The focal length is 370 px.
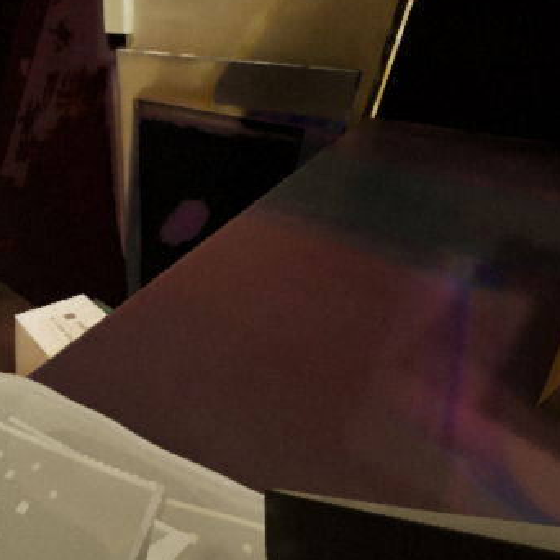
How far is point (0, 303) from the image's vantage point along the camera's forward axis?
1078 millimetres

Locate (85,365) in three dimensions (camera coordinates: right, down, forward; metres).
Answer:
(-0.073, 0.032, 0.120)

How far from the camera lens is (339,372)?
0.497ft

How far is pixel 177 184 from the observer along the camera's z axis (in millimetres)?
584

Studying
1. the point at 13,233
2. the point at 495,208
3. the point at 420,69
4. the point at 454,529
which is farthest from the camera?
the point at 13,233

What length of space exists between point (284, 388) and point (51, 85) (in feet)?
2.630

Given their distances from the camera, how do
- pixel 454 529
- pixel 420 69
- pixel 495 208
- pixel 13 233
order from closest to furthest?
pixel 454 529 < pixel 495 208 < pixel 420 69 < pixel 13 233

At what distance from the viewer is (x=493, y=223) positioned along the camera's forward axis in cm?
28.6

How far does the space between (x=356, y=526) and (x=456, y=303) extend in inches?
6.73

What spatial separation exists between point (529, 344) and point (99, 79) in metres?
0.691

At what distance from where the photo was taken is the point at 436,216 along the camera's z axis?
0.924 feet

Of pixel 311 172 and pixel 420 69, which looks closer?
pixel 311 172

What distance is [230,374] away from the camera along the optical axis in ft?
0.448

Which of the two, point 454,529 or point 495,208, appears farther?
point 495,208

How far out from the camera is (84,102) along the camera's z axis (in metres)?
0.622

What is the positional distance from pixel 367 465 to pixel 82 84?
0.750 metres

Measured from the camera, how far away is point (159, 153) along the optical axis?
22.36 inches

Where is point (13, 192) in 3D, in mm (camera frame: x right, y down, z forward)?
(-754, -253, 853)

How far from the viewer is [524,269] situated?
243 mm

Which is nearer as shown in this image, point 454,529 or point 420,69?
point 454,529

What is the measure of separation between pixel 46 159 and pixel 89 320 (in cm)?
45.8

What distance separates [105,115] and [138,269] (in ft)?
0.987

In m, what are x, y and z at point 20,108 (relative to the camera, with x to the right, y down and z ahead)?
(-0.595, -0.399, 0.694)
